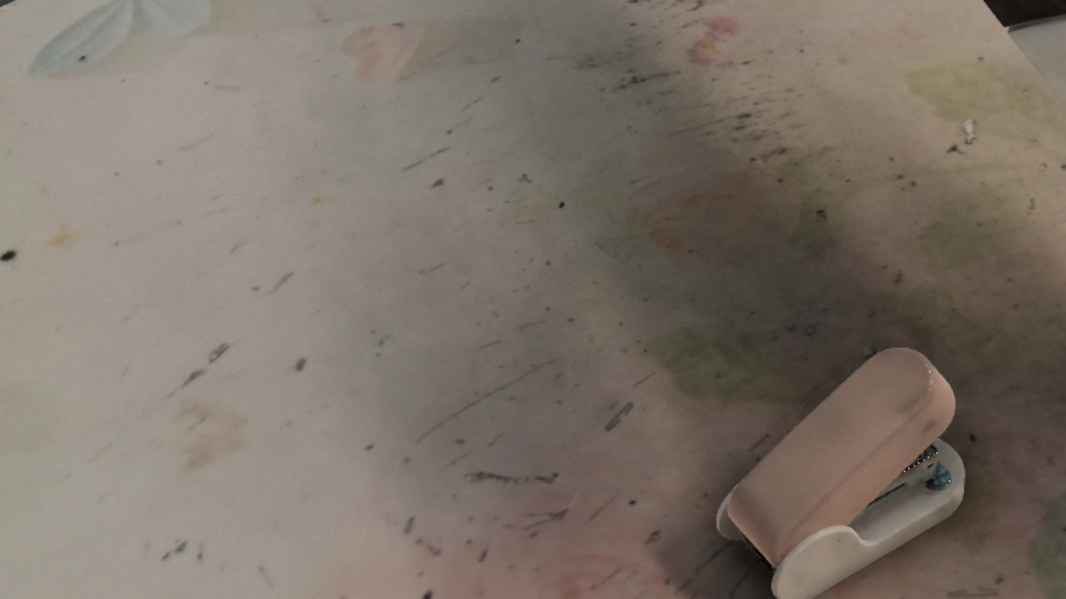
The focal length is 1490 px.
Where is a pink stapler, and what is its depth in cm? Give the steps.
Pixel: (897, 472)
Endpoints: (764, 563), (954, 399)
Size in pixels = sqrt((954 - 764)^2 + (563 - 399)^2) = 251 px
Real size ≈ 6.1 cm
Distance = focal length * real size / size in pixels = 1490 * 6.1 / 251 = 36.2 cm
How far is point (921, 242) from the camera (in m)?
0.457
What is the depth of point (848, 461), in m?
0.364
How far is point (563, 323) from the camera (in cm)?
47.2
